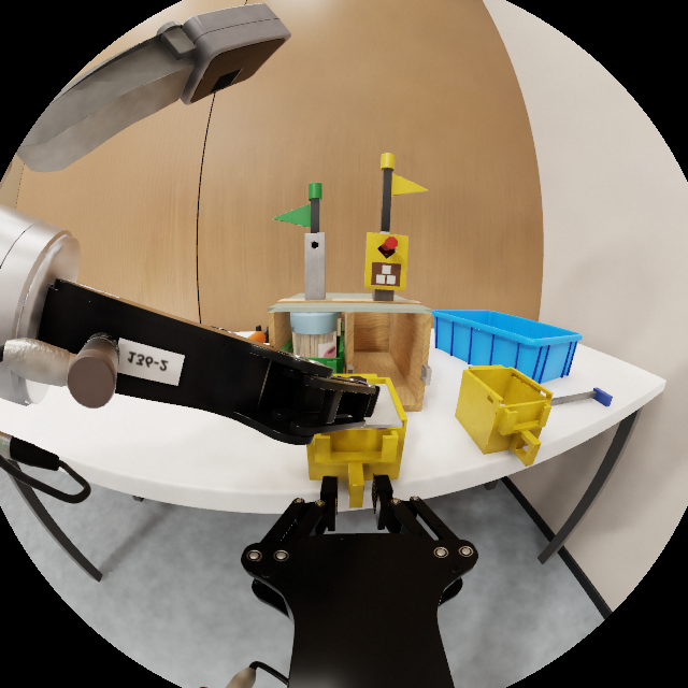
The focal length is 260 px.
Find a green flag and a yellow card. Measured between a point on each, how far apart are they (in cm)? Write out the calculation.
Green flag: pixel (312, 218), depth: about 24.3 cm
Yellow card: pixel (376, 278), depth: about 24.1 cm
Gap in the image plane: about 9.1 cm
Depth gap = 24.3 - 24.1 = 0.2 cm
Straight-line distance = sqrt(gap in the image plane^2 + depth gap^2) = sqrt(9.1^2 + 0.2^2) = 9.1 cm
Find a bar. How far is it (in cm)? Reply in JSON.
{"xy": [567, 399], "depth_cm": 23.0}
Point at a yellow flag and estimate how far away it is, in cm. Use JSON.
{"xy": [392, 185], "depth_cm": 23.5}
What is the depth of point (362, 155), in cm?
52.2
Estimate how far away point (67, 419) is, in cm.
16.8
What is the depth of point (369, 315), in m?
0.398
